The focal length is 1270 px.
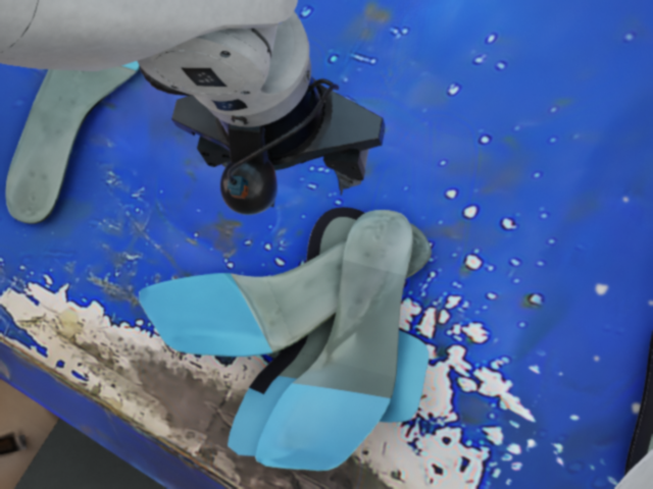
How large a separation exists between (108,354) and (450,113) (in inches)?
13.75

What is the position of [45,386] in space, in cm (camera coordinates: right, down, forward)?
(-24.2, 12.2, 109.2)

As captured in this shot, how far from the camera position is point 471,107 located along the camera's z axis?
1.073 meters

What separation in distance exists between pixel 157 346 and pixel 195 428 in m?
0.075

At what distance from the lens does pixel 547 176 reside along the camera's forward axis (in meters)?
1.048

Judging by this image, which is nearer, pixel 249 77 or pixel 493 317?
pixel 249 77

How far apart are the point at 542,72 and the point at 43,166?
1.417 ft

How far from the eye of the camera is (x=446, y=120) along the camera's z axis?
3.515 ft

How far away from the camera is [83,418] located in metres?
1.099

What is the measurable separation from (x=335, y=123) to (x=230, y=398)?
0.273 meters

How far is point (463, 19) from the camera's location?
1.097m

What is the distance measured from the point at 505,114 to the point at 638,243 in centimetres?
15.5

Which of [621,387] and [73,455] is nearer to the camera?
[621,387]

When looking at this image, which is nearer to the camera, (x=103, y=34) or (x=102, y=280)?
(x=103, y=34)

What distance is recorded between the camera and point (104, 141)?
110.0cm

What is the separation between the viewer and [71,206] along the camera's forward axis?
1086 millimetres

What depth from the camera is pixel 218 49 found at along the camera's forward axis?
2.280ft

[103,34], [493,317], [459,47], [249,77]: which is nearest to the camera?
[103,34]

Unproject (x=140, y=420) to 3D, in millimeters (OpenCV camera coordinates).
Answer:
(-150, 142, 1025)

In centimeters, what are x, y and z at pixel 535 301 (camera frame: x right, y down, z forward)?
(16.8, 4.5, 101.9)

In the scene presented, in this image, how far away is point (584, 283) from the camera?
1019 mm

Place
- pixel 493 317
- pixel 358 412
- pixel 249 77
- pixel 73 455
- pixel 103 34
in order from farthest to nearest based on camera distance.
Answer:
pixel 73 455 → pixel 493 317 → pixel 358 412 → pixel 249 77 → pixel 103 34

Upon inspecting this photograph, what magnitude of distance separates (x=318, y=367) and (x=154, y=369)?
0.466 ft
